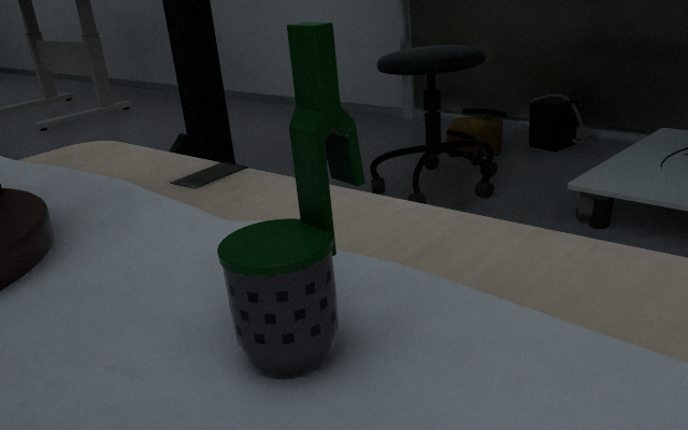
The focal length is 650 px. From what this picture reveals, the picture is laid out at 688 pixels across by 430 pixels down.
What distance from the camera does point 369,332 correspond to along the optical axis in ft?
0.514

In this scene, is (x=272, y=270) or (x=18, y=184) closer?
(x=272, y=270)

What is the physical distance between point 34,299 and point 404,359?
11.2 cm

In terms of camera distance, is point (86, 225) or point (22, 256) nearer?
point (22, 256)

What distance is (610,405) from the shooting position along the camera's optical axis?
125mm

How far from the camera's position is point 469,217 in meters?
0.265

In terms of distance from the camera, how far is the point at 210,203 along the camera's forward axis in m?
0.309

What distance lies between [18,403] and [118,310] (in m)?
0.040

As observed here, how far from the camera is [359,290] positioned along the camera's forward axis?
0.579ft

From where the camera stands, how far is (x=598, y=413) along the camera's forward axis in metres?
0.124

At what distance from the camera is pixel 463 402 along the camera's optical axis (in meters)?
0.130

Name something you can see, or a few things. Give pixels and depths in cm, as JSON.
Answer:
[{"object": "infuser", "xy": [260, 267], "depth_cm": 12.9}]

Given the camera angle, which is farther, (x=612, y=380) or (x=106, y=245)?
(x=106, y=245)

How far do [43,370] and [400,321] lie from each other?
86mm

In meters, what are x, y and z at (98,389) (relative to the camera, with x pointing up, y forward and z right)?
(-0.039, 0.144, -0.055)

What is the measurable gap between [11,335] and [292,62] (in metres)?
0.105

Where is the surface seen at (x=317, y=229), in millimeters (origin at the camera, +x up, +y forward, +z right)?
(-3, 144, -6)

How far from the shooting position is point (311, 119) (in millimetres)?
136
